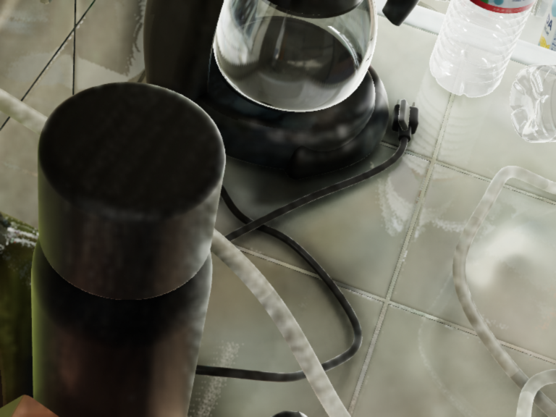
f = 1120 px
Prompt: How far away from the viewer does the clear water bottle at (486, 51) sit, in inches? Leave out the unit.
Response: 35.2

Prompt: What is the depth value of pixel (458, 186), in inches? Leave out the unit.
Response: 34.3

Prompt: Distance, the clear water bottle at (486, 51) to pixel (78, 343), in inches? Leave out the unit.
Response: 21.8

Prompt: Compute the depth of pixel (344, 131) in camera coordinates. Give it in inches. Leave out the unit.
Response: 33.1

Prompt: Is pixel (78, 343) nearer to the camera than pixel (457, 137), or the other way round?
Response: pixel (78, 343)

